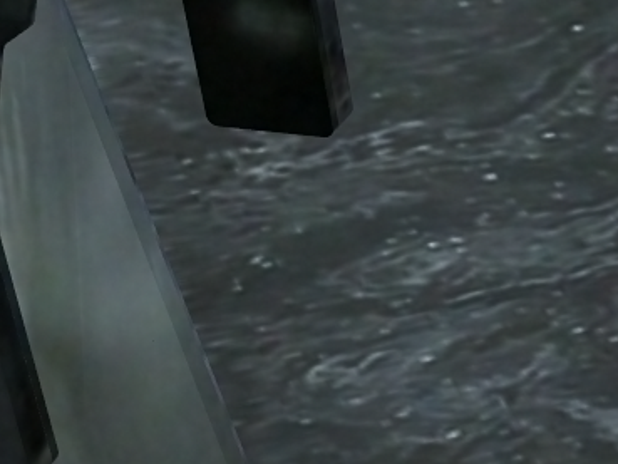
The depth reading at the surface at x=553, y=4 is 0.566 metres.
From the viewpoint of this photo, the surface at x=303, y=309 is 0.499 metres away.
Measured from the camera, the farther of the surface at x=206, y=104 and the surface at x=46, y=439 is the surface at x=206, y=104.
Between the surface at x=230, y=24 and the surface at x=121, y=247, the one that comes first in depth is the surface at x=230, y=24.
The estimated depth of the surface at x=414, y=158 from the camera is 0.530 metres.
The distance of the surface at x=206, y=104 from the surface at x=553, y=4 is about 0.148 metres.
